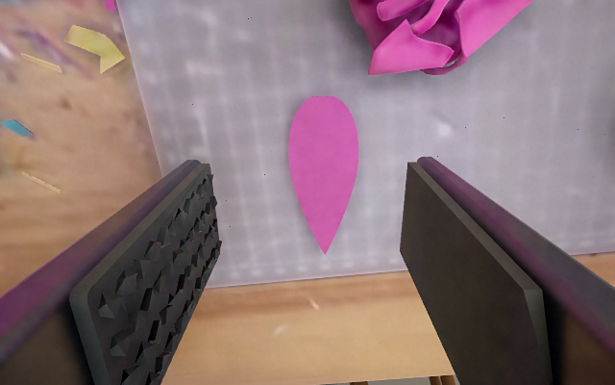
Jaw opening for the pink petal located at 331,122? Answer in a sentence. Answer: The pink petal located at 331,122 is approximately 0.025 meters in width.
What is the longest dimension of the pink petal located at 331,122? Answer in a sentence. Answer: The maximum extent of the pink petal located at 331,122 is roughly 0.063 meters.
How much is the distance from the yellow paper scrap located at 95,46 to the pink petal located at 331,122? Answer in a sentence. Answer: Measured point to point, the yellow paper scrap located at 95,46 and the pink petal located at 331,122 are 0.086 meters apart.
